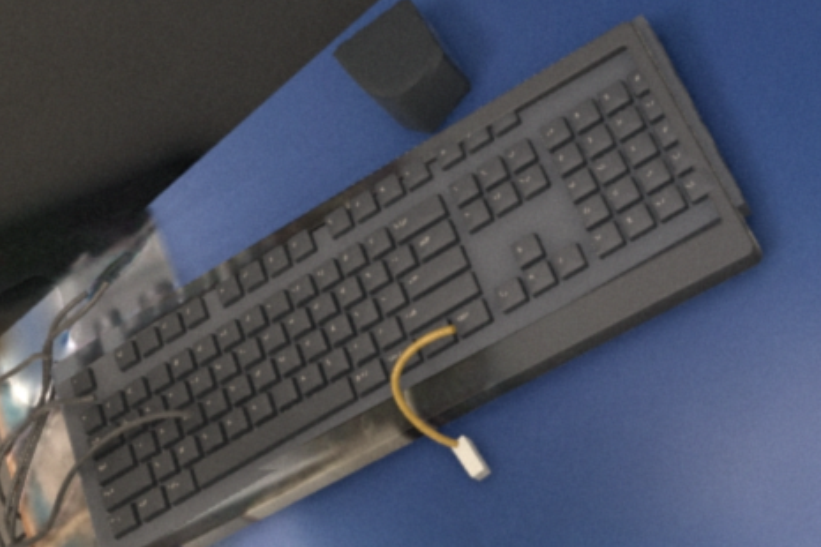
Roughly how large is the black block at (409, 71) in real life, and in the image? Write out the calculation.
Real span ≈ 7.8 cm
Endpoints: (369, 24), (447, 116)
Span in the image = √((447 - 369)² + (116 - 24)²) = 121 px
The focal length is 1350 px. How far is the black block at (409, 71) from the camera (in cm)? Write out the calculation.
Depth = focal length × real span / span in the image = 1350 × 7.8 / 121 = 87.0 cm
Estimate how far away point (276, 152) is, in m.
0.915
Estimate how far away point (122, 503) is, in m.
0.852
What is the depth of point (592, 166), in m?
0.753
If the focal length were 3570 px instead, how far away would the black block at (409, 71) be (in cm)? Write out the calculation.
Depth = focal length × real span / span in the image = 3570 × 7.8 / 121 = 230.1 cm
